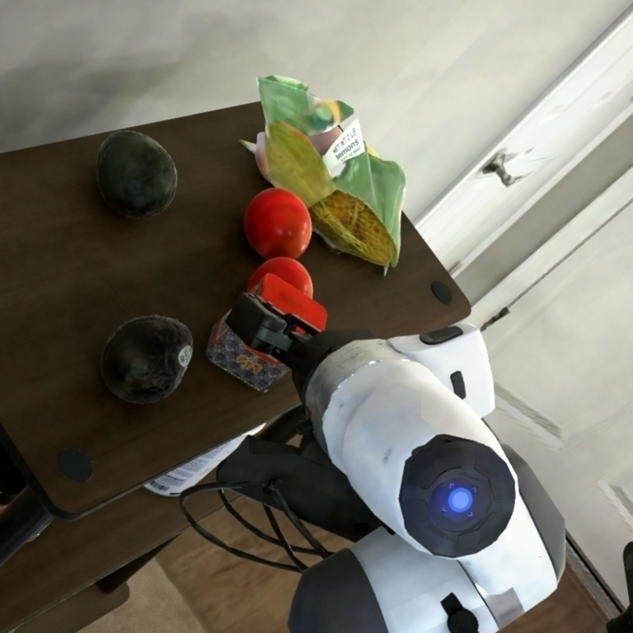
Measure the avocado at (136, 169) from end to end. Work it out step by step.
Physical span ≈ 7.1 cm
Edge pixels: (136, 132), (136, 218)
Apparent span = 218 - 132 = 86 px
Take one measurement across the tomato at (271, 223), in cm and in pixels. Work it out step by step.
Physical span ≈ 6.1 cm
Edge pixels: (244, 224), (311, 222)
Apparent span = √((311 - 244)² + (224 - 222)²) = 67 px
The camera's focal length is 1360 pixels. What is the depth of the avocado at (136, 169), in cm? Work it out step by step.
Depth = focal length · physical span / apparent span = 1360 · 7.1 / 86 = 112.3 cm
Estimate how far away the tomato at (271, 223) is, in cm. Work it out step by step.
Depth = focal length · physical span / apparent span = 1360 · 6.1 / 67 = 123.8 cm
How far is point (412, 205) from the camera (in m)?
2.68
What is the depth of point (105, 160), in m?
1.13
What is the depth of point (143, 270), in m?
1.14
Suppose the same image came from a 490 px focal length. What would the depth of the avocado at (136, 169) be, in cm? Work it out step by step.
Depth = focal length · physical span / apparent span = 490 · 7.1 / 86 = 40.5 cm
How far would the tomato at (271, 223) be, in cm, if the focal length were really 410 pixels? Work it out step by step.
Depth = focal length · physical span / apparent span = 410 · 6.1 / 67 = 37.3 cm
